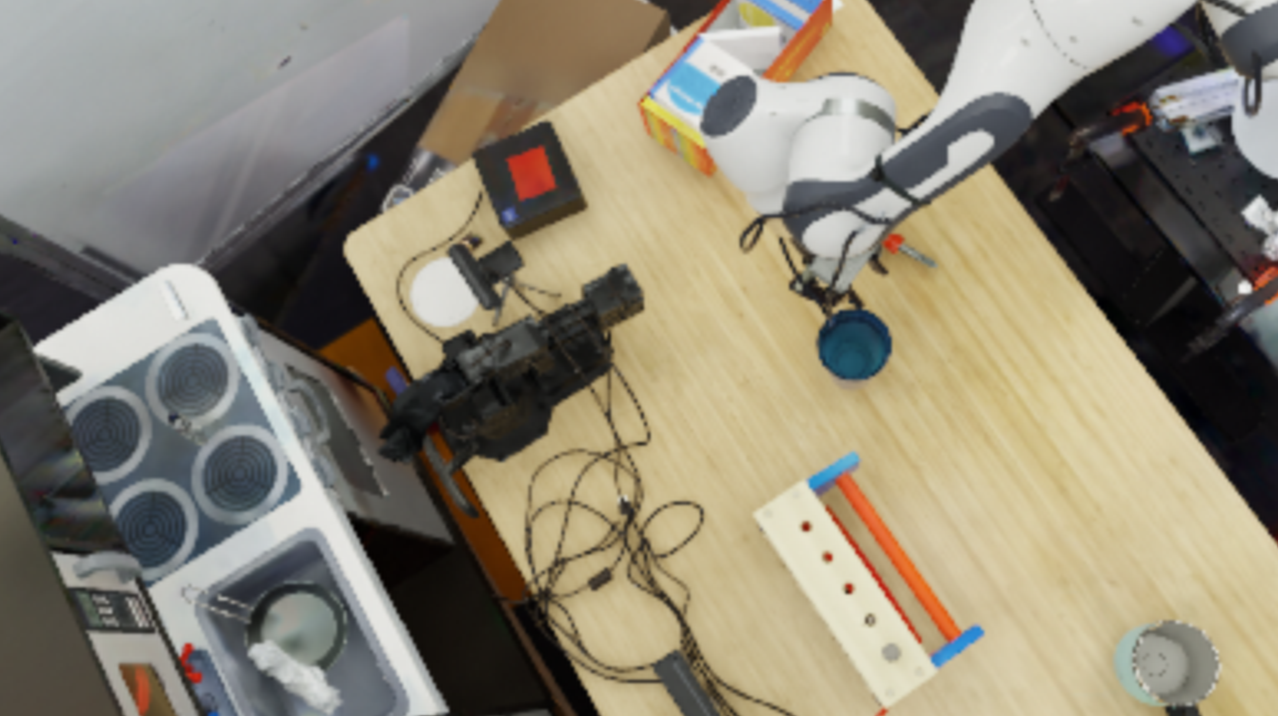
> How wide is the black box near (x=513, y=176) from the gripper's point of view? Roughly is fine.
0.1 meters
